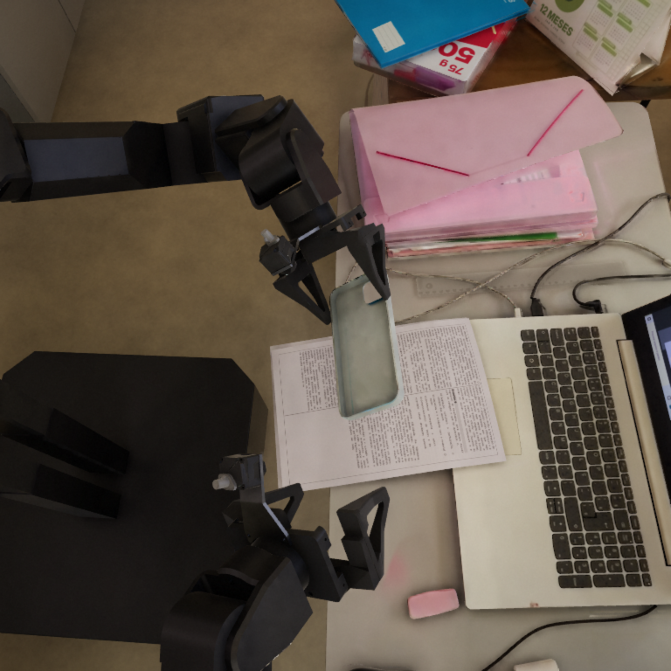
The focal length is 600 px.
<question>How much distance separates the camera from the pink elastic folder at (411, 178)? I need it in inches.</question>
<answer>Looks like 34 in.</answer>
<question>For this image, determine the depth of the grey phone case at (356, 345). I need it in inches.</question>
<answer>Around 26 in.</answer>
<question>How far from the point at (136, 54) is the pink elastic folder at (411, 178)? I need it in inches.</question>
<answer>Just about 67 in.</answer>
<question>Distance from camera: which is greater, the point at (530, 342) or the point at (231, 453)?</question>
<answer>The point at (231, 453), by depth.</answer>
